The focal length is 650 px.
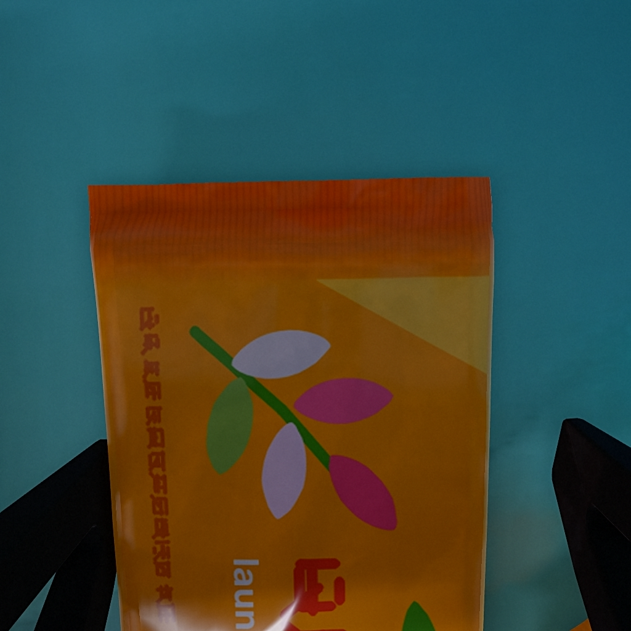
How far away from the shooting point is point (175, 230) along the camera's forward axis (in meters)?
0.10

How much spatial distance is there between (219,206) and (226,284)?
0.01 meters

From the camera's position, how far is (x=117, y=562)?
4.29 inches

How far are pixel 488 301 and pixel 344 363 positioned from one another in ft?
0.08

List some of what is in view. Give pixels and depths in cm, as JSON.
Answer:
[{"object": "orange soap package", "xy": [248, 426], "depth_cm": 10.3}]

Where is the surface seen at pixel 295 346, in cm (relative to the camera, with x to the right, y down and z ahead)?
(-0.3, 0.5, 10.1)

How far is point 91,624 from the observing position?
0.333 feet

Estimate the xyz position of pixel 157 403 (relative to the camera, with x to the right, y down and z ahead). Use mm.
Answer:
(-25, 14, 103)

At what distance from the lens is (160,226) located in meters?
0.10

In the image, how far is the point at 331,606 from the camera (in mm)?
108

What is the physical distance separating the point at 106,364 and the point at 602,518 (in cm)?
8.2

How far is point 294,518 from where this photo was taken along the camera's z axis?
0.346 feet

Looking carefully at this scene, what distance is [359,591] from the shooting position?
10.8cm

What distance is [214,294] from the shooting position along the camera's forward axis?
100mm
